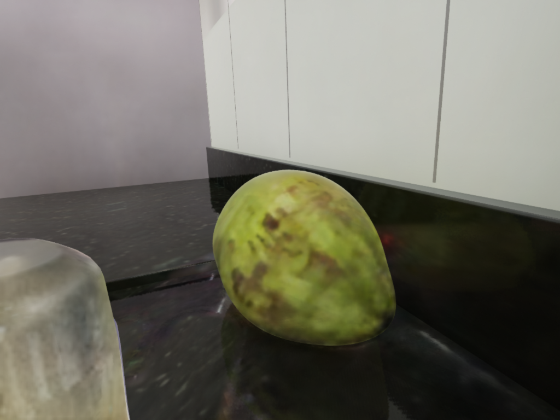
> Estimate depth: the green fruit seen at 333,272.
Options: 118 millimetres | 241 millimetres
241 millimetres
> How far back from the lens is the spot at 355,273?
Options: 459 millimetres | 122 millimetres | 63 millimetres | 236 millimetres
236 millimetres
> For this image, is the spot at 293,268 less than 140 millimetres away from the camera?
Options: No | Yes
No
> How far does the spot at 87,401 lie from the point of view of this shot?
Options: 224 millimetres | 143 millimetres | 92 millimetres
92 millimetres
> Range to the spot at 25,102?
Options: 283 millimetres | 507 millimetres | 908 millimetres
908 millimetres
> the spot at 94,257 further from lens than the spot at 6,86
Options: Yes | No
No
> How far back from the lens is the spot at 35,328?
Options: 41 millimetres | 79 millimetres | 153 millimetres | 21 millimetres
79 millimetres
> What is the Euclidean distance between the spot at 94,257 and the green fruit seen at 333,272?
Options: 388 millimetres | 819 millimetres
388 millimetres
